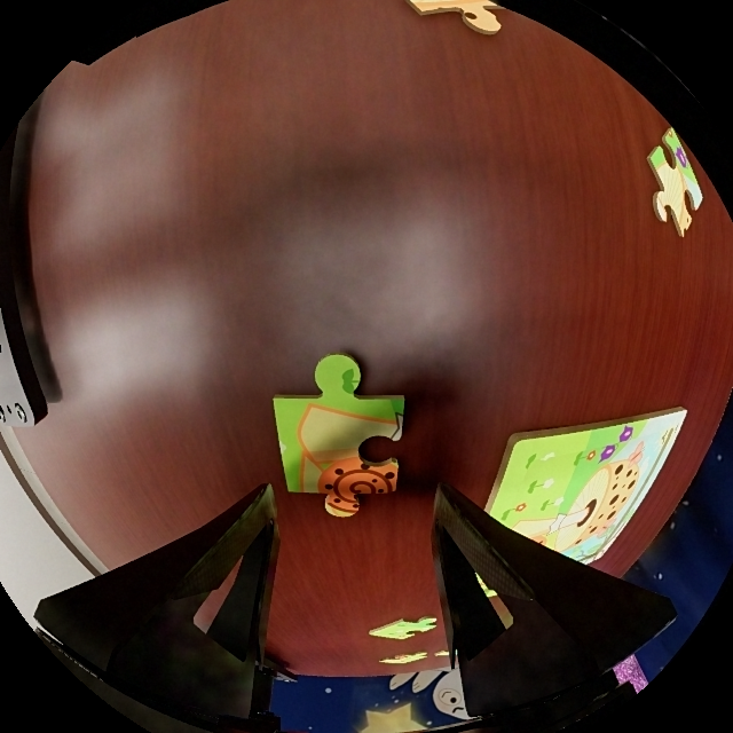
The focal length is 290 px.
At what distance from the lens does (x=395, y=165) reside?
6.7cm

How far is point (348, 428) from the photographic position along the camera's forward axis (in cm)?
9.2

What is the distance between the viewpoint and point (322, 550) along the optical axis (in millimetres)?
122

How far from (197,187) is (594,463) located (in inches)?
7.71

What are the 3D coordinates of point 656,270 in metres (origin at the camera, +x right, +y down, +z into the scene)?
(0.126, -0.041, 0.077)

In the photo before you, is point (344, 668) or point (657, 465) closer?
point (657, 465)

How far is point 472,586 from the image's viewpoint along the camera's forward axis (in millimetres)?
67

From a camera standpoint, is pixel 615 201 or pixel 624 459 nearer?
pixel 615 201

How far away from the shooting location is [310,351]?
8.6 cm

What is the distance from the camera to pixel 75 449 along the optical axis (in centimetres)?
10.0

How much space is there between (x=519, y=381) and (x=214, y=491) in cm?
12.9

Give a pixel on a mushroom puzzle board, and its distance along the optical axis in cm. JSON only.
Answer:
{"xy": [572, 495], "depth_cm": 11.5}

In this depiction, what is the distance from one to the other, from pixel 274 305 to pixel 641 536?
0.375 metres

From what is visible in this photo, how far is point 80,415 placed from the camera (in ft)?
0.301

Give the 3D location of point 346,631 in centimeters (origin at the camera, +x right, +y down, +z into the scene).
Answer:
(-1.7, 22.2, 17.4)

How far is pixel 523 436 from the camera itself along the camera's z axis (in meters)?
0.097

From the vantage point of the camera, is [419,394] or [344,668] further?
[344,668]

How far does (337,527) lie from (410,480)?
41 millimetres
